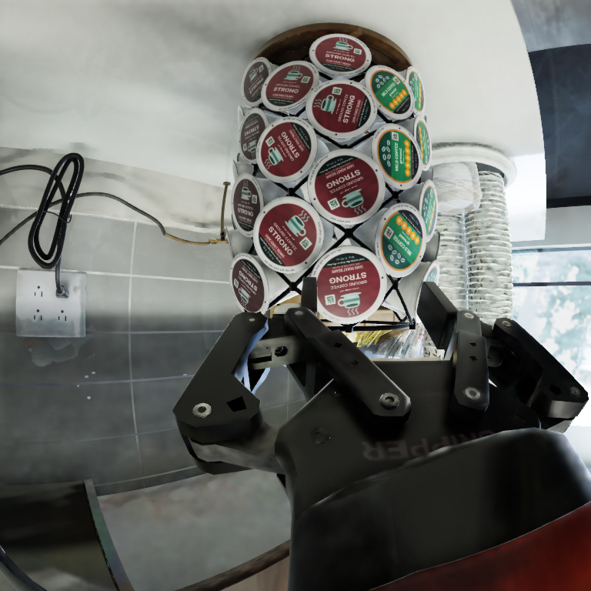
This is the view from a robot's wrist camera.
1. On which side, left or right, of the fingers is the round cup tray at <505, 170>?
Right
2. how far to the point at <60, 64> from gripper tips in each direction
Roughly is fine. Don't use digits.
Left thirty centimetres / up twenty-two centimetres / forward eleven centimetres
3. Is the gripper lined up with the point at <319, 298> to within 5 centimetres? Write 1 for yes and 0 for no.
1
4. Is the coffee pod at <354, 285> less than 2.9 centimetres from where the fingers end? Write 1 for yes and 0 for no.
1
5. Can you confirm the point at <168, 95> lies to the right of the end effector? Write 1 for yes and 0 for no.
0
